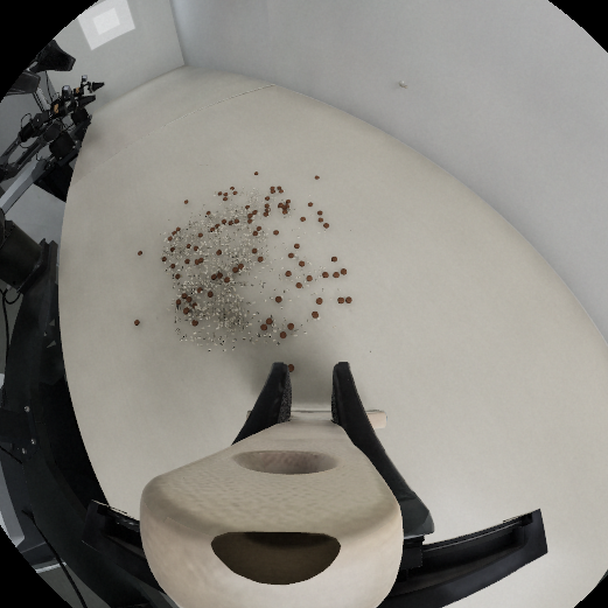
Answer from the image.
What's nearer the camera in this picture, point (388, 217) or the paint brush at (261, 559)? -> The paint brush at (261, 559).
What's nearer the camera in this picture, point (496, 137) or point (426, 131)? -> Point (496, 137).
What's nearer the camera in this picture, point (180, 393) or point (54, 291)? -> Point (180, 393).
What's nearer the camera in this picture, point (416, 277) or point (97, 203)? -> Point (416, 277).
